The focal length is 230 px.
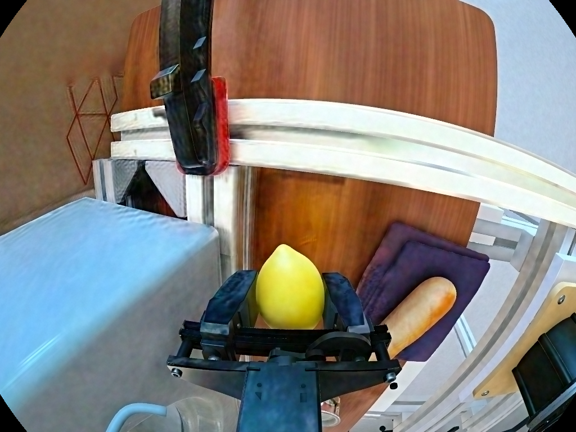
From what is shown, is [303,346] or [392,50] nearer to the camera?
[303,346]

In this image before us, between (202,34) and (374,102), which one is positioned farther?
(374,102)

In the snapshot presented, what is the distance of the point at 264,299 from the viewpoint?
117 millimetres

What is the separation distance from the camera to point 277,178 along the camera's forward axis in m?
0.169

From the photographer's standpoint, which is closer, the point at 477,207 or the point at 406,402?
the point at 477,207

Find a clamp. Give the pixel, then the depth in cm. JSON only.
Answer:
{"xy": [184, 24], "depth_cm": 8.7}

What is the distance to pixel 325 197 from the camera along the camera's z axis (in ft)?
0.539

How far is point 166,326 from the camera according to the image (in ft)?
0.320

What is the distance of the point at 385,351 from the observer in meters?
0.088

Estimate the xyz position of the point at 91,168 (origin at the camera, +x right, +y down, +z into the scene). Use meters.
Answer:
(-0.222, -0.054, 0.195)

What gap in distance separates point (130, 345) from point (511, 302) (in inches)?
11.24

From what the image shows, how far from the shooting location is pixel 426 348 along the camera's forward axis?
0.171m

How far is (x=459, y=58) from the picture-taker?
106 mm

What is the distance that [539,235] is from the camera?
0.116 meters

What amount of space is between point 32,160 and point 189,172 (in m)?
0.181

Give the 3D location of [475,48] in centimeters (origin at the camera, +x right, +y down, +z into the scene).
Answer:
(13.6, -12.2, 9.8)

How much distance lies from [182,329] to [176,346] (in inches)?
1.05

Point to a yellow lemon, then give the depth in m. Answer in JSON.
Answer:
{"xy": [288, 288], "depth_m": 0.113}

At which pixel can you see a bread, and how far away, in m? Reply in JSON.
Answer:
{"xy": [420, 318], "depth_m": 0.135}

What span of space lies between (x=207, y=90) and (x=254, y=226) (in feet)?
0.359
